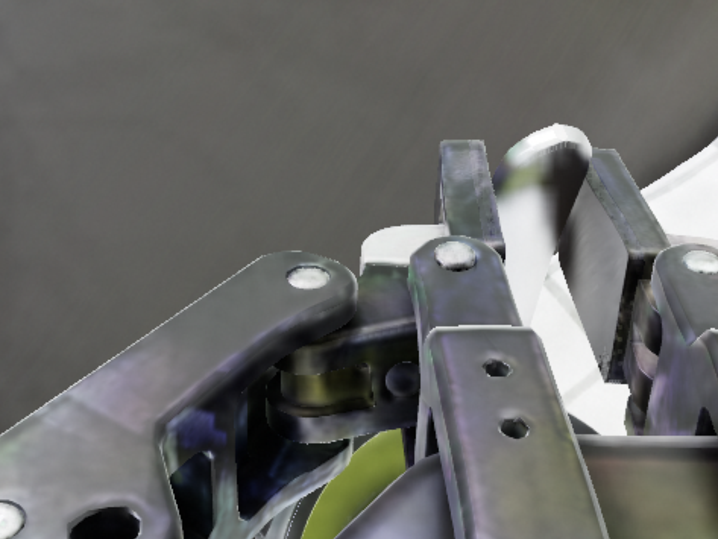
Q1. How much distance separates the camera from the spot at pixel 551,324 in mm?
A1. It's roughly 340 mm from the lens.

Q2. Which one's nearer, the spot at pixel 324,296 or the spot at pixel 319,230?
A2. The spot at pixel 324,296 is nearer.

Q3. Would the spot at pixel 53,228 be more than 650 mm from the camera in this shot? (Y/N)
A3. N

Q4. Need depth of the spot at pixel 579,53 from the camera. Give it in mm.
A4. It's about 380 mm away.

